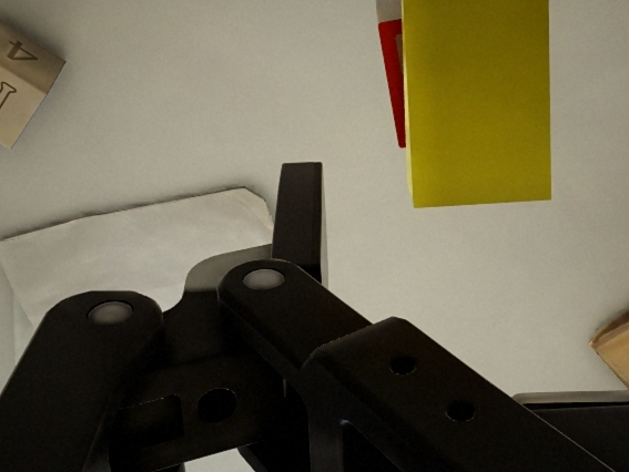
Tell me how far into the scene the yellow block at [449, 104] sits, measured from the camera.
18.5 cm
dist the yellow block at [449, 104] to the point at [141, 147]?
22.2 cm
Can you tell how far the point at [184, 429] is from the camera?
11.4 cm
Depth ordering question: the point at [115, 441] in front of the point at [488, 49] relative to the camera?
yep
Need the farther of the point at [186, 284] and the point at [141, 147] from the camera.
the point at [141, 147]
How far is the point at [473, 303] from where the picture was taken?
42.8 cm
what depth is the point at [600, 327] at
43.5 cm
